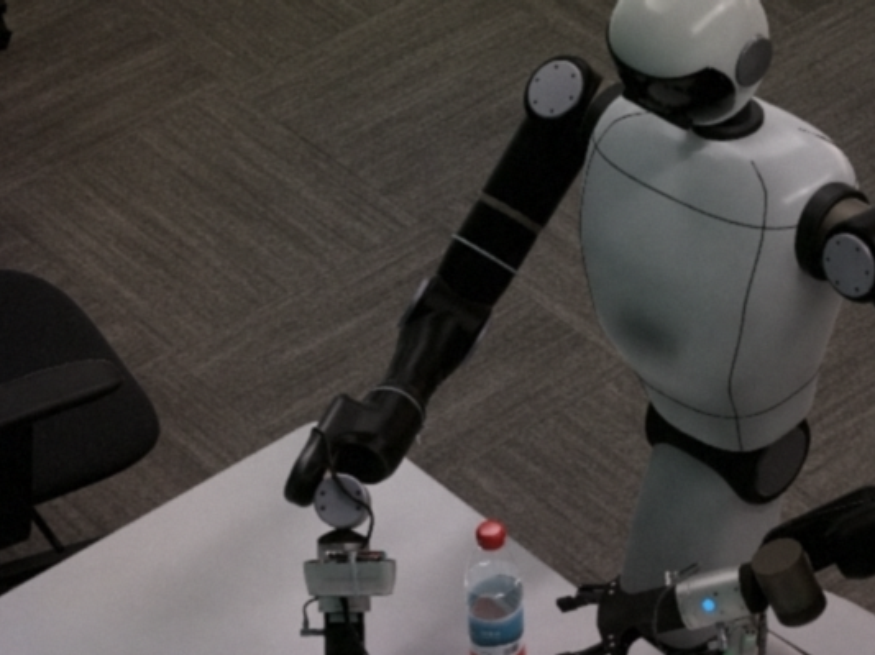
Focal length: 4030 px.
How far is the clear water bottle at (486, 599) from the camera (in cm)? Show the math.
Actual size ≈ 6.3 cm
Edge pixels: (466, 600), (523, 598)
Apparent size = sqrt((523 - 466)^2 + (600 - 598)^2) = 57 px
Distance = focal length * actual size / apparent size = 4030 * 6.3 / 57 = 445.4 cm
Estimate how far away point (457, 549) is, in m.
4.68
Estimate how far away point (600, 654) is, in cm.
436.6
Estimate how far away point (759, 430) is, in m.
4.58
